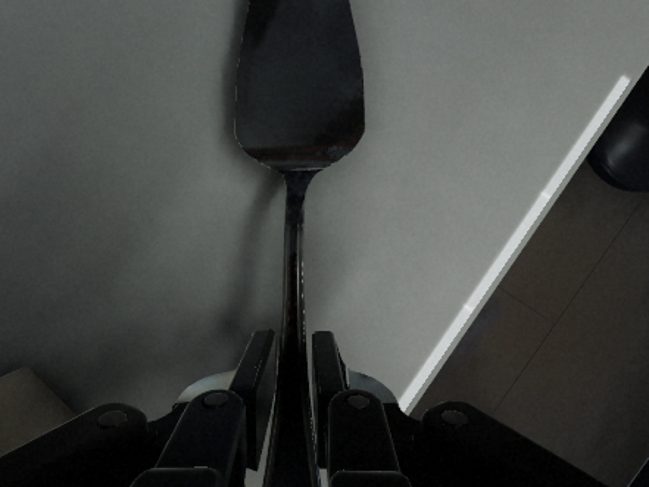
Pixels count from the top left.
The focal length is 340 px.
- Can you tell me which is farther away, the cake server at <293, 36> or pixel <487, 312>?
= pixel <487, 312>
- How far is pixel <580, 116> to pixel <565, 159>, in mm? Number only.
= 18
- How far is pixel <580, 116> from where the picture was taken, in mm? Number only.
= 144
